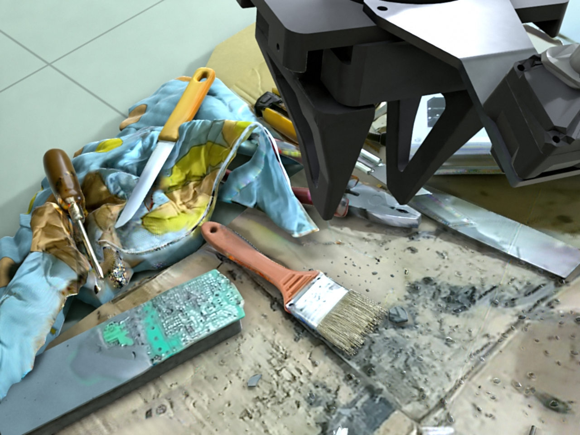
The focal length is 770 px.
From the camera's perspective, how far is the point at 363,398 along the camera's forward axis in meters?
0.492

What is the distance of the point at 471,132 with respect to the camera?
0.286 m

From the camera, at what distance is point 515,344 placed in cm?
51.1

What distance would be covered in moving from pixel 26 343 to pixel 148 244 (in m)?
0.117

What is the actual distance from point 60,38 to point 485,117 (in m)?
0.692

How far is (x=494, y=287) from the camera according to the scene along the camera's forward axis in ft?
1.781

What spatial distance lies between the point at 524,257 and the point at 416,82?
1.110 ft

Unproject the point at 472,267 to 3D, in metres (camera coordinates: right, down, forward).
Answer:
(0.133, 0.036, 0.557)

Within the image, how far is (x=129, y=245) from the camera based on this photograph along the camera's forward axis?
0.569 meters

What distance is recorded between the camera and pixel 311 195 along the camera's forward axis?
0.321 meters

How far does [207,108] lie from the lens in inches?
25.82

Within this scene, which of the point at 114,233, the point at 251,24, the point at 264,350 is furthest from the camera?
the point at 251,24

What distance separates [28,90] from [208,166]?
10.20 inches

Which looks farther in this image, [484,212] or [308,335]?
[484,212]

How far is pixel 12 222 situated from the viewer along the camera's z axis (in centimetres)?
63.2

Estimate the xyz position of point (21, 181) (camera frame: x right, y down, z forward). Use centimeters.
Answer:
(-23.3, -3.2, 66.6)

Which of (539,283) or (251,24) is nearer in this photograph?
(539,283)
